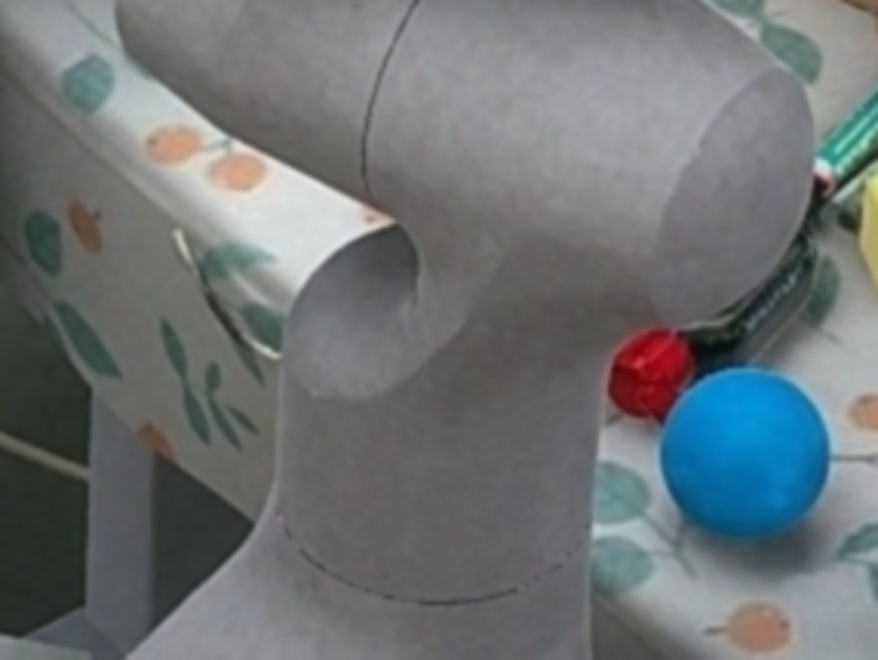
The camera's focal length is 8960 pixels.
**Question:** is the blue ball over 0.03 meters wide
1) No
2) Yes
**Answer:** 2) Yes

